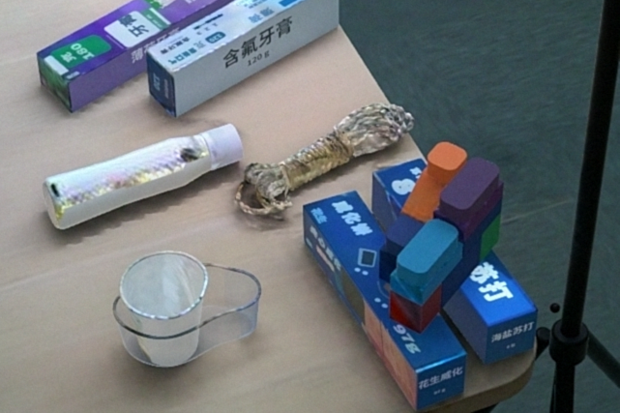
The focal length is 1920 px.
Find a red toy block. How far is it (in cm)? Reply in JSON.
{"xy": [416, 314], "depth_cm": 159.0}
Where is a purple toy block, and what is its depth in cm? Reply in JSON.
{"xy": [457, 200], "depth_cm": 158.4}
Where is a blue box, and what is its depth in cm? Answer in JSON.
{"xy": [341, 240], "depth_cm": 168.0}
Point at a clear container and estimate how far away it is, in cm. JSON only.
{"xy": [230, 291], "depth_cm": 168.5}
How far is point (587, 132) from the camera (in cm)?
154.4
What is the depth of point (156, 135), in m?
1.85
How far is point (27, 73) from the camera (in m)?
1.92
